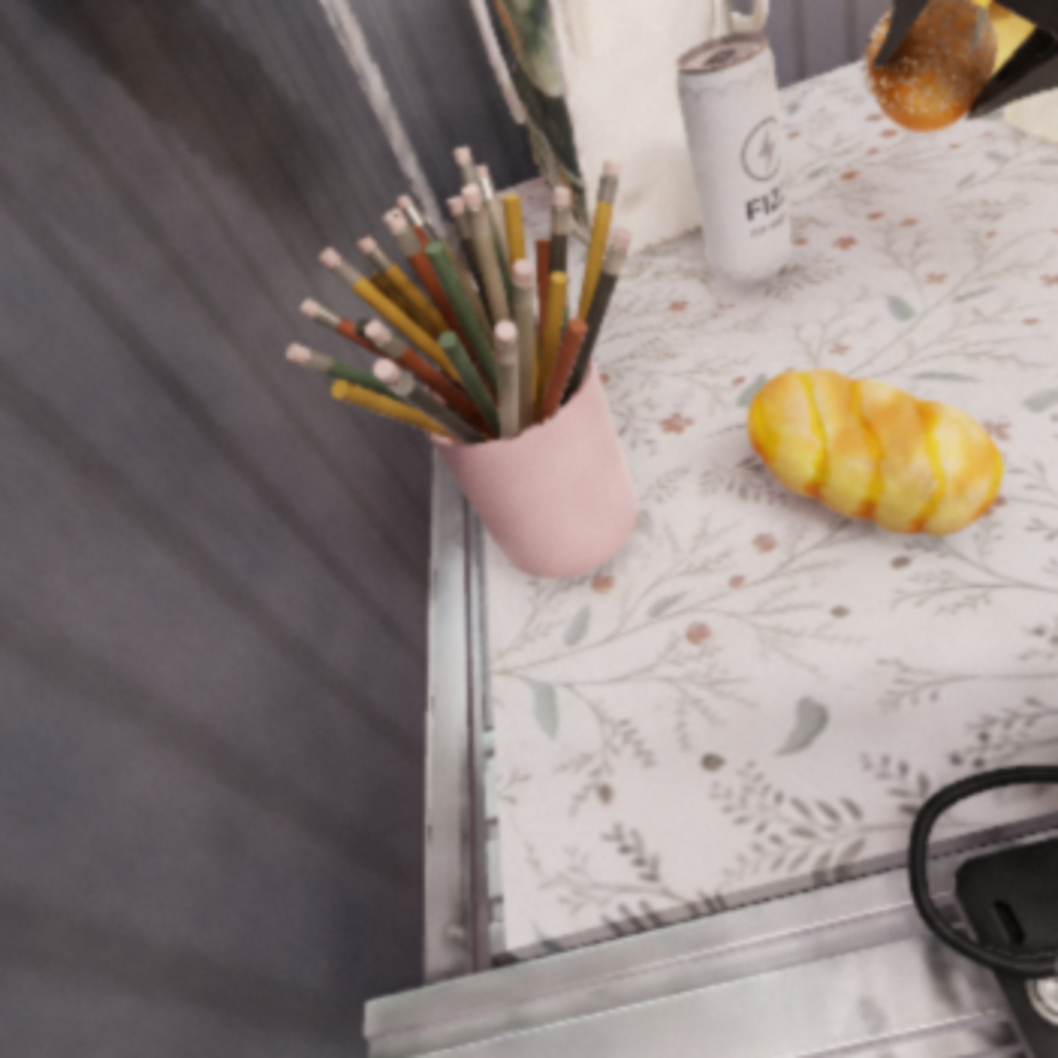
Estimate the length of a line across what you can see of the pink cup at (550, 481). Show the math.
Actual span: about 7.7 cm
Edge pixels: (476, 515), (622, 449)
Span in pixels = sqrt((622 - 476)^2 + (515 - 449)^2) = 160 px
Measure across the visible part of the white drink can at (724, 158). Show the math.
Actual span: about 5.7 cm
Edge pixels: (690, 162), (782, 153)
Span in pixels = sqrt((782 - 690)^2 + (162 - 153)^2) = 92 px
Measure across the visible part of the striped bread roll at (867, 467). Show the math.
Actual span: about 6.1 cm
Edge pixels: (851, 518), (895, 386)
Span in pixels = sqrt((895 - 851)^2 + (518 - 386)^2) = 139 px
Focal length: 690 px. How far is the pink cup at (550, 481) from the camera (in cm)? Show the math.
Distance = focal length * actual span / span in pixels = 690 * 7.7 / 160 = 33.2 cm
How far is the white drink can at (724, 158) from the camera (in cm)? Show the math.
Distance = focal length * actual span / span in pixels = 690 * 5.7 / 92 = 42.8 cm
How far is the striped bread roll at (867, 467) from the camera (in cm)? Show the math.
Distance = focal length * actual span / span in pixels = 690 * 6.1 / 139 = 30.3 cm
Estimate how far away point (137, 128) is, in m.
0.284
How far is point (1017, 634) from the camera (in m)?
0.269
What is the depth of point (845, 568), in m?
0.311
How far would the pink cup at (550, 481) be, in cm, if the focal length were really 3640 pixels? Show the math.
Distance = focal length * actual span / span in pixels = 3640 * 7.7 / 160 = 175.2 cm
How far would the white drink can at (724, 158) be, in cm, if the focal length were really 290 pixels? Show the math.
Distance = focal length * actual span / span in pixels = 290 * 5.7 / 92 = 18.0 cm
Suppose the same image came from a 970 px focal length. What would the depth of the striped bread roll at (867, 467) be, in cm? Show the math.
Distance = focal length * actual span / span in pixels = 970 * 6.1 / 139 = 42.6 cm
